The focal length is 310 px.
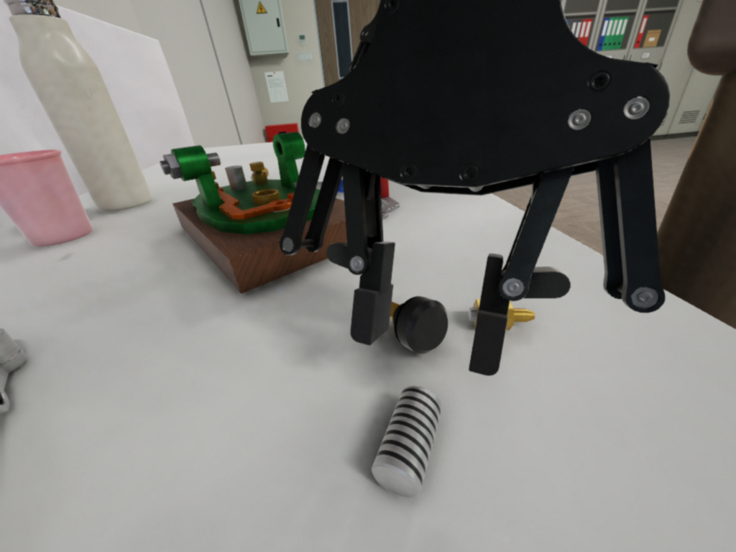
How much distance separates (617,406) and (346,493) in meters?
0.11

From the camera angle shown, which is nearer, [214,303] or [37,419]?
[37,419]

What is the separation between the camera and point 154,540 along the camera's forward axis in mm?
92

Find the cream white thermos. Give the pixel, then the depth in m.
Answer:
(93,157), 0.369 m

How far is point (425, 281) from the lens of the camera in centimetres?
20.6

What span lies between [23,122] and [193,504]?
0.73m

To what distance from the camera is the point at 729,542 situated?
83 mm

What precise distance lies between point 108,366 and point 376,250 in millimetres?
156

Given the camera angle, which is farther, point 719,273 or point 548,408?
point 719,273

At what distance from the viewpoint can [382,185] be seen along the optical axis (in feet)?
1.16

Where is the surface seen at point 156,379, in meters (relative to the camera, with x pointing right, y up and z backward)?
(-0.101, -0.050, -0.146)

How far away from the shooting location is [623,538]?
8.5 centimetres

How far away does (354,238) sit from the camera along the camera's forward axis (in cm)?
9.8

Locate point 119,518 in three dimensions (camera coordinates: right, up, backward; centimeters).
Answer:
(-7.9, -7.7, -9.7)

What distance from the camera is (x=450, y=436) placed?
113mm

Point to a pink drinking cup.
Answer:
[35,192]

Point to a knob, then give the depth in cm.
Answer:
(425, 331), 13.9 cm

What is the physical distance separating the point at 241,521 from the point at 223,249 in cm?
15.4

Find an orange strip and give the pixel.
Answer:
(231, 207)

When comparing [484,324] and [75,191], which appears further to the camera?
[75,191]

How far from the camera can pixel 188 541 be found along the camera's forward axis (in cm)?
9.1
